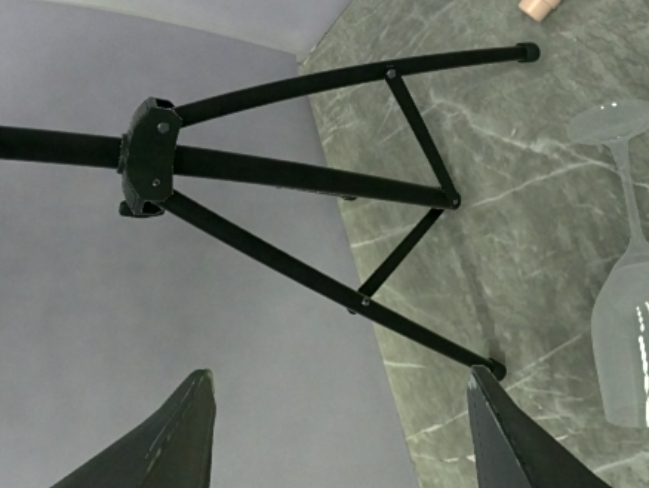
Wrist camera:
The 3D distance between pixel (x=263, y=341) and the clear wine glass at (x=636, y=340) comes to 32.8 centimeters.
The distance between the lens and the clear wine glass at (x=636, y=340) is 18.7 centimeters.
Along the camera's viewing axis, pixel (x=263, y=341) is 41.3 centimeters out.
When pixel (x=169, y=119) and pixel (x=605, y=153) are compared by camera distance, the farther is pixel (x=605, y=153).
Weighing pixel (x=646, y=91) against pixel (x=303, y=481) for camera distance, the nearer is pixel (x=646, y=91).
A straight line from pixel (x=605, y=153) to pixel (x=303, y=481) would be 38.7 centimeters long.
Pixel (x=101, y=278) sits 35.5 centimeters from the camera.
